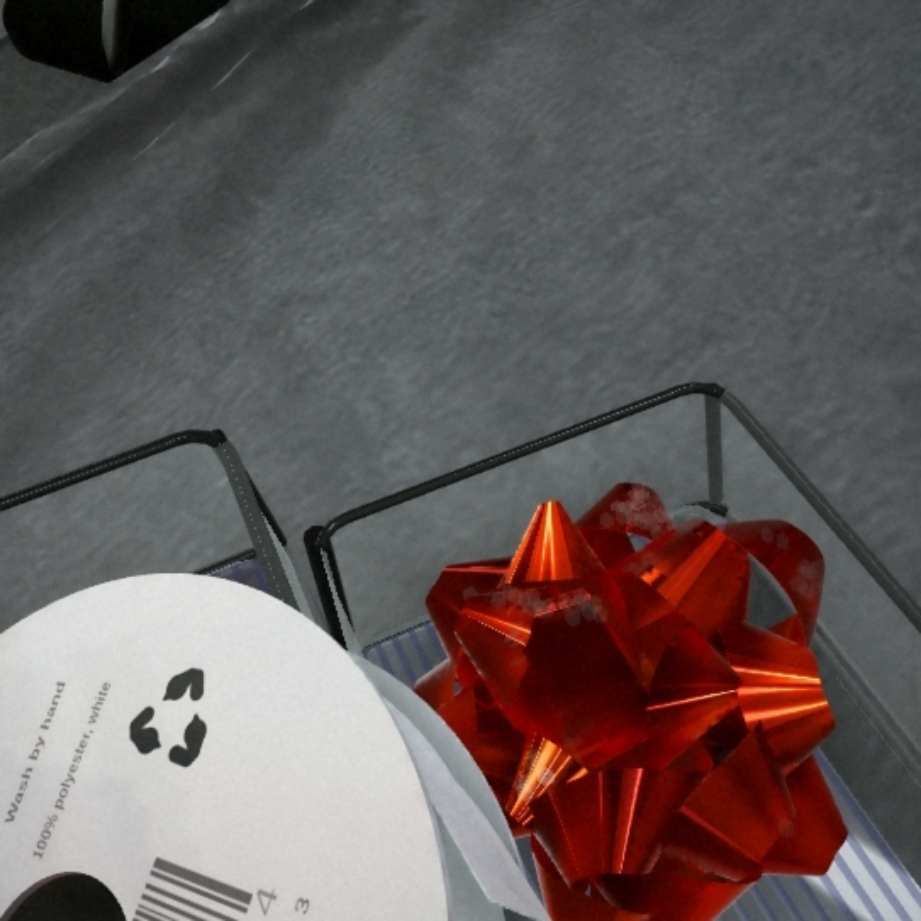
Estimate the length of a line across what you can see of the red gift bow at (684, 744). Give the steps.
Actual size ≈ 5.8 cm
Edges: (551, 501), (757, 878)
Size in the image = √((757 − 551)² + (878 − 501)²) = 430 px
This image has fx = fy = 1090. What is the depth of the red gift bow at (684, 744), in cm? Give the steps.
Distance = focal length × actual size ÷ size in the image = 1090 × 5.8 ÷ 430 = 14.7 cm
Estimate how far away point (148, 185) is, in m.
0.31
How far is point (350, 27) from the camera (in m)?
0.35
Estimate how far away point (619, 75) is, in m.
0.30
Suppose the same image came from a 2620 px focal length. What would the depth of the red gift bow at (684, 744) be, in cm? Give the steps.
Distance = focal length × actual size ÷ size in the image = 2620 × 5.8 ÷ 430 = 35.3 cm
